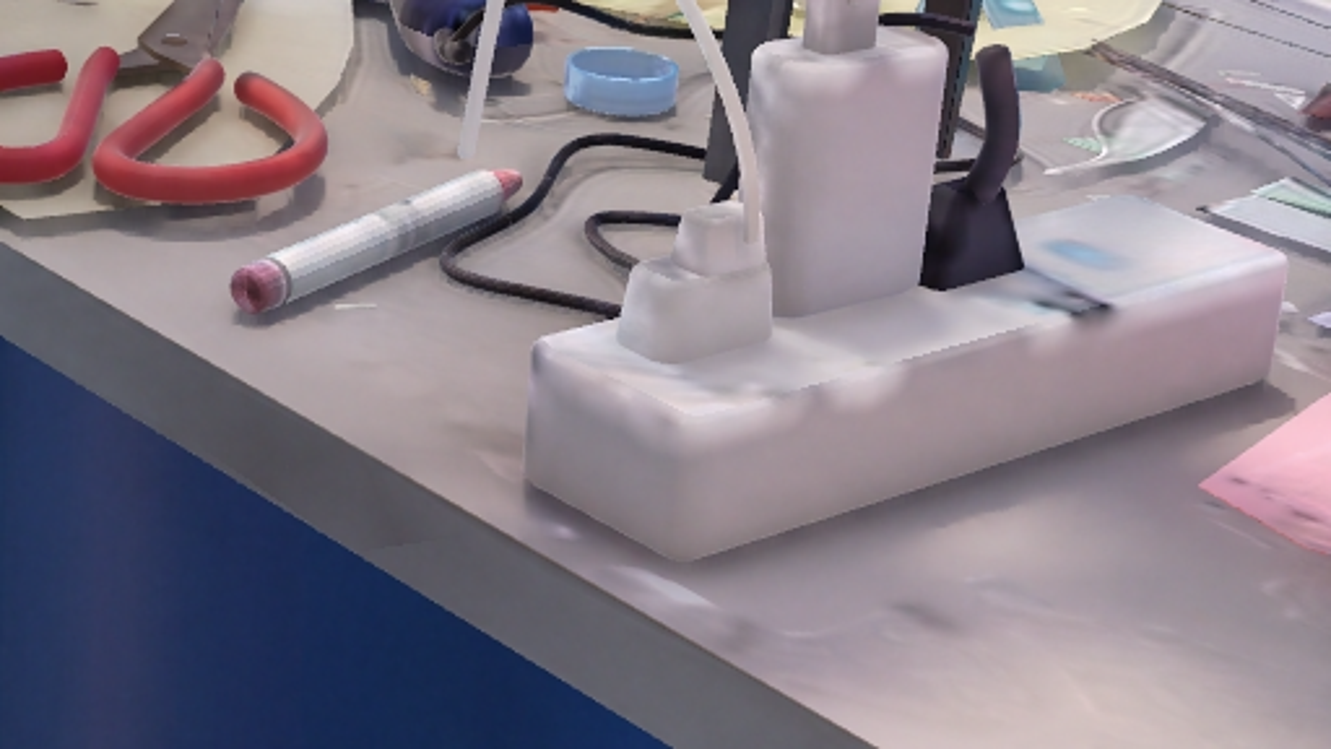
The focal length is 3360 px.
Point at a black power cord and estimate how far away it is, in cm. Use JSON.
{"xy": [544, 183], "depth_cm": 87.7}
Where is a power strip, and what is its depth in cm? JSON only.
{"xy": [851, 388], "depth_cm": 69.1}
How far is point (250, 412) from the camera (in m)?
0.744
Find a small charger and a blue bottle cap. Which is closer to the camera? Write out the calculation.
Small charger: pixel (664, 313), depth ≈ 68.6 cm
Blue bottle cap: pixel (635, 94), depth ≈ 94.4 cm
Comparison: 68.6 < 94.4
Closer: small charger
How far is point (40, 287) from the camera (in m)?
0.802
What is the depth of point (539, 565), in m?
0.676
